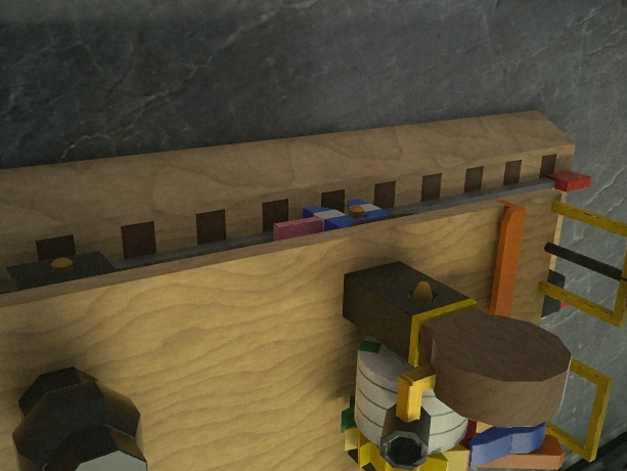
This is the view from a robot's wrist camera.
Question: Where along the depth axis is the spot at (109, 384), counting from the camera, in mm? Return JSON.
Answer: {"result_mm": 183}

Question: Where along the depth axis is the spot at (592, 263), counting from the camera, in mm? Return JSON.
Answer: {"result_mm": 254}

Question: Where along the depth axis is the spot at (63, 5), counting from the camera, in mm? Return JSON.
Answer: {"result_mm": 229}

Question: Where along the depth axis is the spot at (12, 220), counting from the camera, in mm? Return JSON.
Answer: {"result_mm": 218}

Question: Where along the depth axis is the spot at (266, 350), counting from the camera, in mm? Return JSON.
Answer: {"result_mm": 209}

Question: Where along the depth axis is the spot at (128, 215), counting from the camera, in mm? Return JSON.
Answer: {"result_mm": 233}

